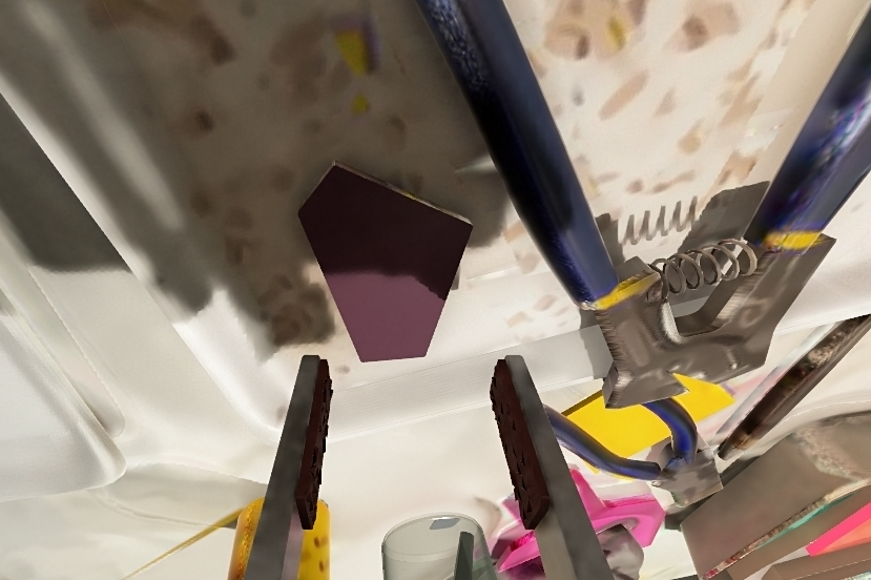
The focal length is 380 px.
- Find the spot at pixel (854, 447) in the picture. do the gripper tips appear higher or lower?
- The gripper tips are higher in the picture.
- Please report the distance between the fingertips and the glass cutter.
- I estimate 23.0 cm.
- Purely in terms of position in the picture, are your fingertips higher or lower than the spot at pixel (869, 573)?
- The fingertips are higher in the picture.
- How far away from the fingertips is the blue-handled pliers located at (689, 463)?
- Distance is 22.4 cm.
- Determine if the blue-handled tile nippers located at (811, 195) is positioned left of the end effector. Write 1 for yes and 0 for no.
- 0
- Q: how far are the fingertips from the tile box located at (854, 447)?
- Estimated at 30.0 cm.
